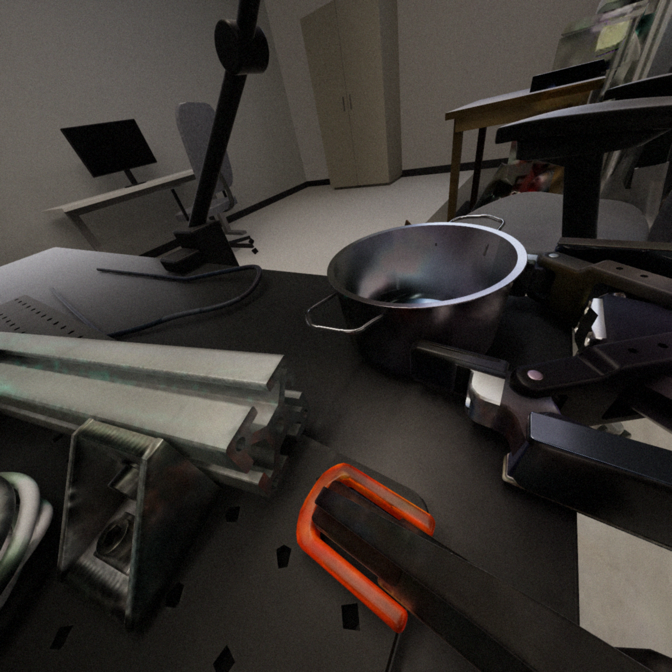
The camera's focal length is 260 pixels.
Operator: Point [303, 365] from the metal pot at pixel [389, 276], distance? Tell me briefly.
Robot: Estimated: 8.9 centimetres.
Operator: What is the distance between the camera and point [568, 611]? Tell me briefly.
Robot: It's about 7.1 centimetres away.
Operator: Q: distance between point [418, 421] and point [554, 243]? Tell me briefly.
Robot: Estimated: 78.1 centimetres.
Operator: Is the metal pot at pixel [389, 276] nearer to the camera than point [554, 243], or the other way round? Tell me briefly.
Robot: The metal pot at pixel [389, 276] sits closer.
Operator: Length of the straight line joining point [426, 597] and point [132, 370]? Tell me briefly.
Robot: My estimate is 13.7 centimetres.
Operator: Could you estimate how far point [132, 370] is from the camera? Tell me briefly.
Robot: Maybe 11.7 centimetres.
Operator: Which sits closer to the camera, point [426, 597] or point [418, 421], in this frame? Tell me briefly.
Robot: The closer one is point [426, 597].
